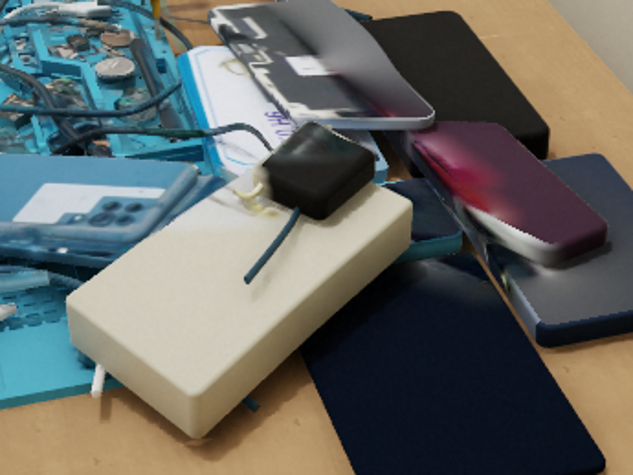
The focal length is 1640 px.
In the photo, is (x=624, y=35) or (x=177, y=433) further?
(x=624, y=35)

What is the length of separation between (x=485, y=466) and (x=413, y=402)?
47 millimetres

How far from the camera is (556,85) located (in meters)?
0.89

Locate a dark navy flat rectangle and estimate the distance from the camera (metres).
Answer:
[422,347], 0.692 metres

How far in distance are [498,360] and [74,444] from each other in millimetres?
178

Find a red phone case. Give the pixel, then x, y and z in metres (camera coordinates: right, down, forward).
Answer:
(492, 167), at (0.084, -0.033, 0.776)

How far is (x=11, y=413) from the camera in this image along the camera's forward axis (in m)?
0.67

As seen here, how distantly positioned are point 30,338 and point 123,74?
226mm

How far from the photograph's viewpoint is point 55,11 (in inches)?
37.69

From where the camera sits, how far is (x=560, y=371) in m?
0.69

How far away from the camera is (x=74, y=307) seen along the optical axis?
67.0cm

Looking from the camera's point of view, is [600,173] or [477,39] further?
[477,39]

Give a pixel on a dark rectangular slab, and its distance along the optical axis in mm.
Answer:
[549, 305], 704 mm

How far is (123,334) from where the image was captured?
65.6 centimetres

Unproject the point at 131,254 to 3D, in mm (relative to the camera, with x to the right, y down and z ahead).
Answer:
(-78, 7, 695)

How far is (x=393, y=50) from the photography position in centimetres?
88.7

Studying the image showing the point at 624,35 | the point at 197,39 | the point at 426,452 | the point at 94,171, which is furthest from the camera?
the point at 197,39

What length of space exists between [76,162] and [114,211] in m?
0.06

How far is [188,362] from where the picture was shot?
64.4cm

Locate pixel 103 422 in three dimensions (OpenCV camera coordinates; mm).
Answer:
(-86, 75, 662)

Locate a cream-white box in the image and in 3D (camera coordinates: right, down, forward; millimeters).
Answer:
(144, 320), at (-69, 33, 663)
